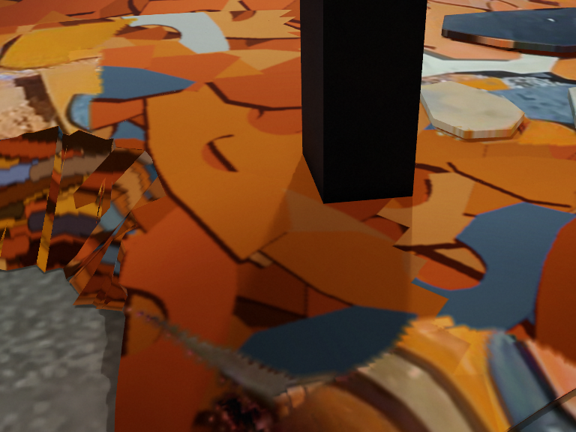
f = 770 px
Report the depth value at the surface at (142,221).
approximately 348 millimetres
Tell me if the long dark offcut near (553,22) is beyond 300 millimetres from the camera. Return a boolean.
true
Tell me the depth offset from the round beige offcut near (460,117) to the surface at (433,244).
approximately -87 millimetres
